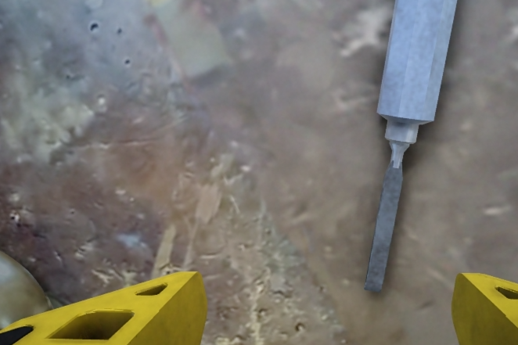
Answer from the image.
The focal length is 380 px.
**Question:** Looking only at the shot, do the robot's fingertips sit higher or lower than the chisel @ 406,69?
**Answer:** In the shot, the robot's fingertips appear lower than the chisel @ 406,69.

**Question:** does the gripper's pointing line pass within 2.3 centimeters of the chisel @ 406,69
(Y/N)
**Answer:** N

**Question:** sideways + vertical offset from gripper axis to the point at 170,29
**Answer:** Shift 9.3 centimeters to the left and 3.8 centimeters up.

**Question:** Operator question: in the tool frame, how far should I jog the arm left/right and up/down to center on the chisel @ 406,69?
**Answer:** The in-plane displacement from the gripper axis to the chisel @ 406,69 amounts to 4.2 centimeters to the right and 2.6 centimeters up.

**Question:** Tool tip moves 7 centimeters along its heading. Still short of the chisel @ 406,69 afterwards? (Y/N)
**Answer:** Y

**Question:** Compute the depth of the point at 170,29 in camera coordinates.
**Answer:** Depth: 23.1 centimeters.

